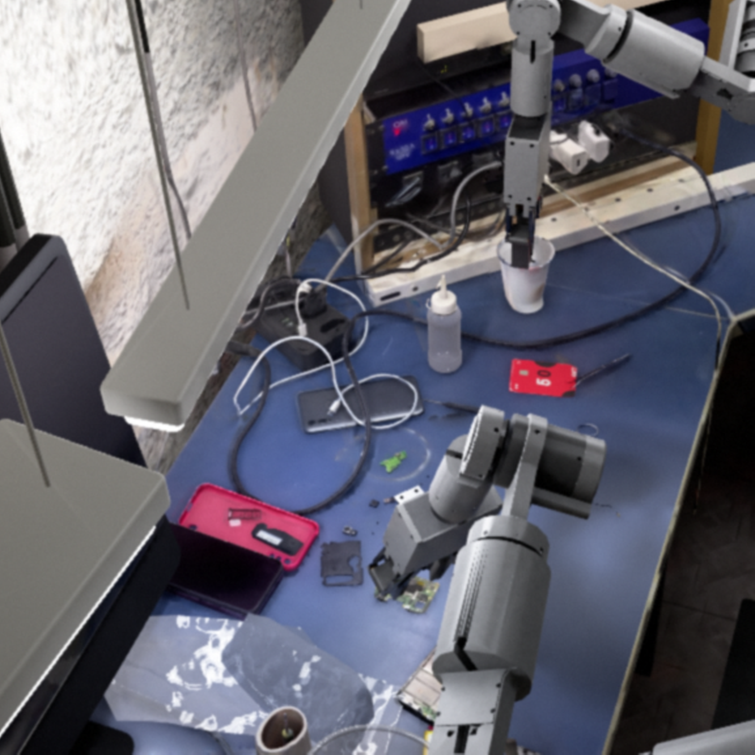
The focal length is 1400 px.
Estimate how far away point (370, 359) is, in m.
1.86
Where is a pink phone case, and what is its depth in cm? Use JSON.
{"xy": [213, 503], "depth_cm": 169.6}
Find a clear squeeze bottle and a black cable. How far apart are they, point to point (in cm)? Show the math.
Clear squeeze bottle: at (450, 359), depth ~ 181.7 cm
Black cable: at (326, 503), depth ~ 167.5 cm
Gap across the image ~ 23.3 cm
Depth gap = 181.7 - 167.5 = 14.2 cm
Total distance = sqrt(gap across the image**2 + depth gap**2) = sqrt(23.3**2 + 14.2**2) = 27.3 cm
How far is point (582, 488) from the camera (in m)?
1.09
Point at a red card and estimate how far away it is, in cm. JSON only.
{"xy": [547, 380], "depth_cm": 180.6}
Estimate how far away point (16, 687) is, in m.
0.76
